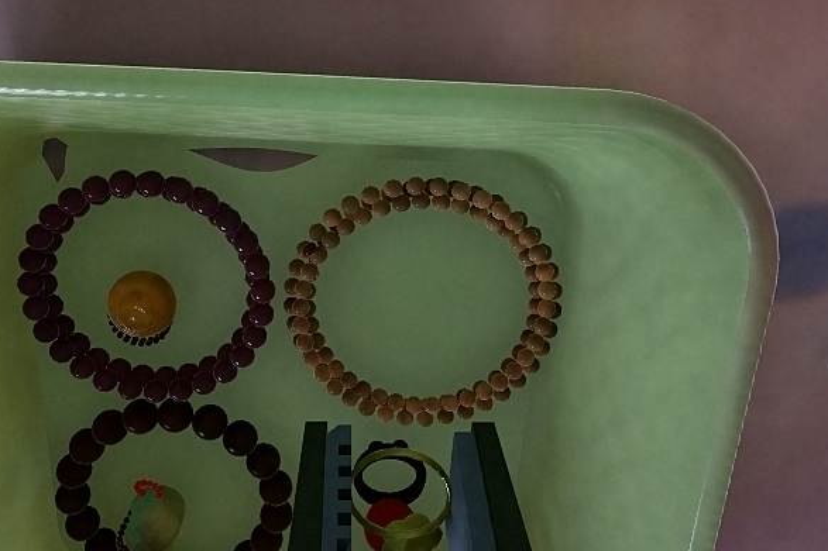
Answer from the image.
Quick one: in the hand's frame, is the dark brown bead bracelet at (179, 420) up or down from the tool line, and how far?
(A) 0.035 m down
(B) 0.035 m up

(A) 0.035 m down

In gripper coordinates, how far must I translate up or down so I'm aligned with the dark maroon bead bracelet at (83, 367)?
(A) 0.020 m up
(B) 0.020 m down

(B) 0.020 m down

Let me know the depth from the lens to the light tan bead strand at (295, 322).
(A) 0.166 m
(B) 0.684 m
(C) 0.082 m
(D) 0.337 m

(A) 0.166 m

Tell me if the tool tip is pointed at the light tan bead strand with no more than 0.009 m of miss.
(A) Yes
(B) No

(B) No

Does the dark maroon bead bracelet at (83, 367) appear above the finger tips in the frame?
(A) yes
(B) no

(A) yes

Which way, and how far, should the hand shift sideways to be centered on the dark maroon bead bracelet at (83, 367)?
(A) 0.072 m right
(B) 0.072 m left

(B) 0.072 m left

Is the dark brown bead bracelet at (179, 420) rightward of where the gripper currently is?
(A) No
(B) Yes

(A) No

